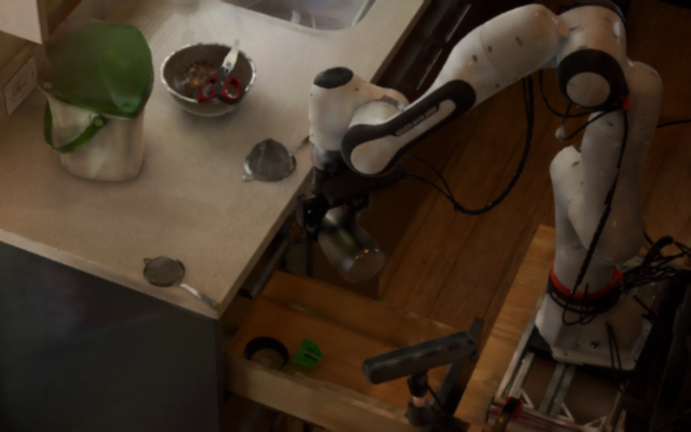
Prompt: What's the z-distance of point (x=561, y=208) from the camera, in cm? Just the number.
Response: 273

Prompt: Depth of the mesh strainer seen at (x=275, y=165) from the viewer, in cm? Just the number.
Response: 302

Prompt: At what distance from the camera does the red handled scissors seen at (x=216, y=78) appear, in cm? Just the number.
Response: 311

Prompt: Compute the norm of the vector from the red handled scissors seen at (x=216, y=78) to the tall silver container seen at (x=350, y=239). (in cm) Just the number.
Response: 55

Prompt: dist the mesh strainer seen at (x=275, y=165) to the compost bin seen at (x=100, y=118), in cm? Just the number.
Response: 38

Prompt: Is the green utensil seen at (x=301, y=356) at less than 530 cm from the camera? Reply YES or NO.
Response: YES

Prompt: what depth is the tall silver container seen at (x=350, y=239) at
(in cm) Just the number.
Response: 277

